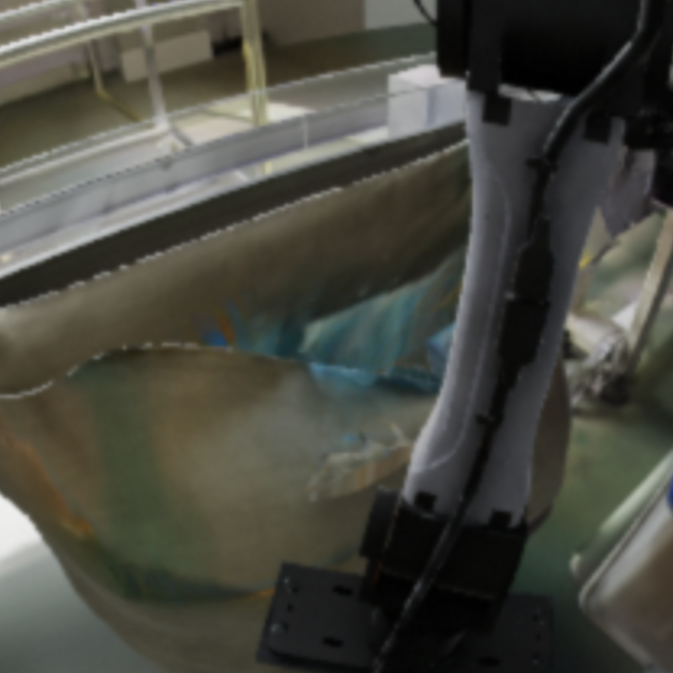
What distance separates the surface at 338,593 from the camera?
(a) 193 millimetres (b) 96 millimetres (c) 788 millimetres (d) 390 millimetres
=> d
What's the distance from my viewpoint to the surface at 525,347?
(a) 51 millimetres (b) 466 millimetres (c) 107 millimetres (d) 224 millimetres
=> d
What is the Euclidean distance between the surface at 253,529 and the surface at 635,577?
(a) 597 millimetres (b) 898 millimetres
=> b
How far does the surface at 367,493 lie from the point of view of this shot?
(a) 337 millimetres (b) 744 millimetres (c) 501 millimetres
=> c
